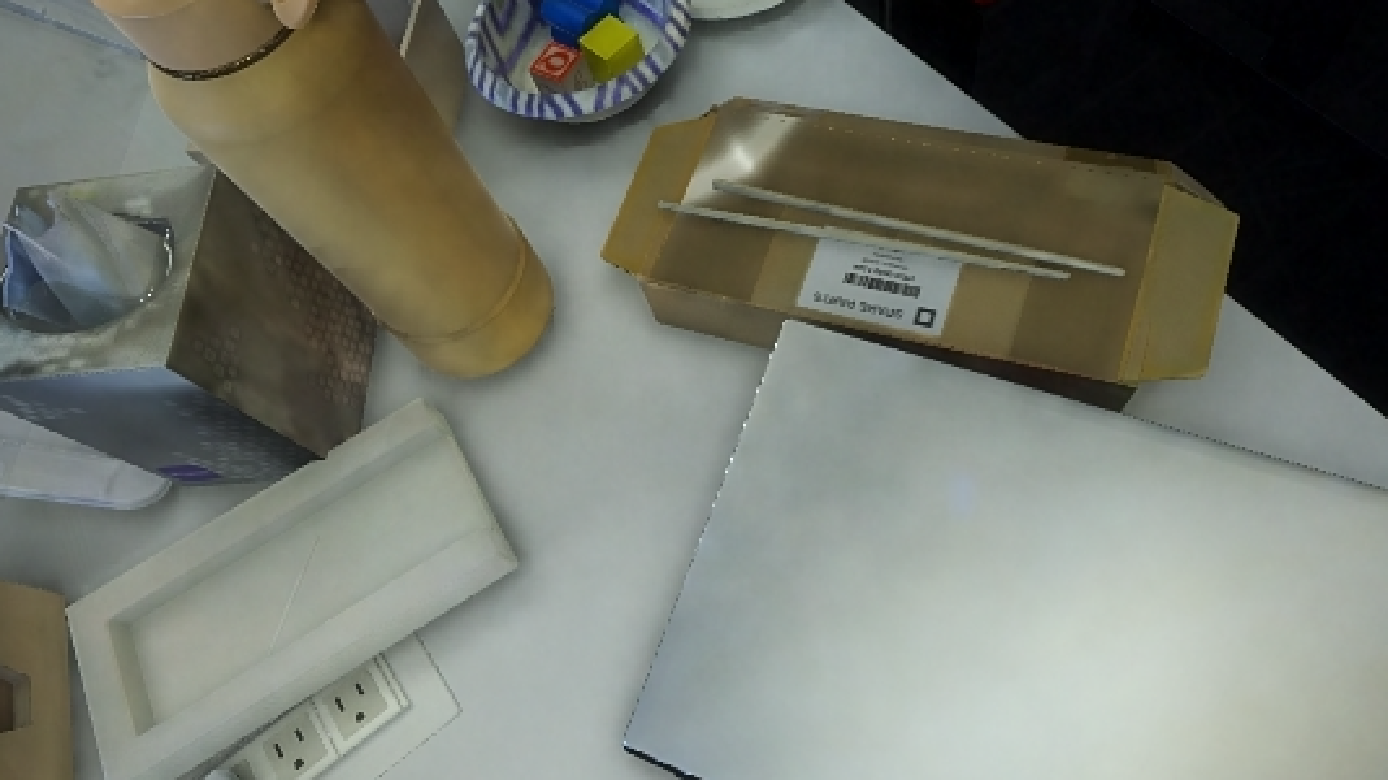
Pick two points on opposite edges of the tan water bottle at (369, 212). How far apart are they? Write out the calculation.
True span ≈ 19.4 cm
Edges: (259, 49), (480, 376)
Span in the image = √((480 - 259)² + (376 - 49)²) = 395 px
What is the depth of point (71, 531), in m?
0.473
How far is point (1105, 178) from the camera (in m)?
0.400
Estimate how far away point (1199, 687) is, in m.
0.325
